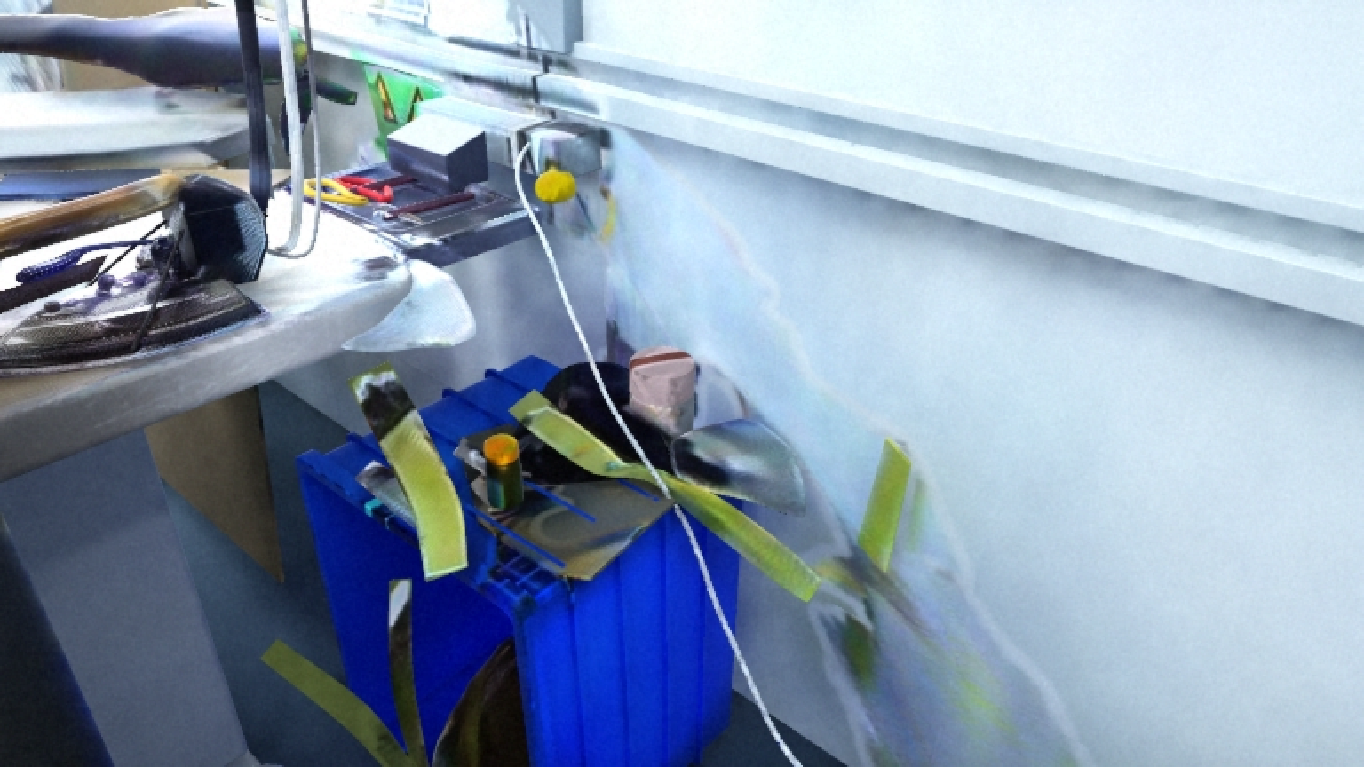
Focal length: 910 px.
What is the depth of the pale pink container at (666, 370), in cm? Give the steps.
Real size: about 11.4 cm
Edge pixels: (662, 346), (662, 436)
Apparent size = 436 - 346 = 90 px
Distance from the camera = focal length * real size / apparent size = 910 * 11.4 / 90 = 115.3 cm
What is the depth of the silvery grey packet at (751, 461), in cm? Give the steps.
Real size: about 17.1 cm
Edge pixels: (673, 439), (802, 476)
Apparent size = sqrt((802 - 673)^2 + (476 - 439)^2) = 134 px
Distance from the camera = focal length * real size / apparent size = 910 * 17.1 / 134 = 116.1 cm
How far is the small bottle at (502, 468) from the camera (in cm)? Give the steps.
Real size: about 8.7 cm
Edge pixels: (500, 435), (506, 509)
Apparent size = sqrt((506 - 500)^2 + (509 - 435)^2) = 74 px
Distance from the camera = focal length * real size / apparent size = 910 * 8.7 / 74 = 107.0 cm
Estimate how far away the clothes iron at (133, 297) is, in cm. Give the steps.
Real size: about 14.5 cm
Edge pixels: (110, 190), (147, 356)
Apparent size = sqrt((147 - 110)^2 + (356 - 190)^2) = 170 px
Distance from the camera = focal length * real size / apparent size = 910 * 14.5 / 170 = 77.6 cm
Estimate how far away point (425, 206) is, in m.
1.118
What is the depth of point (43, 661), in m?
0.552
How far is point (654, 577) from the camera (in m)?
1.077
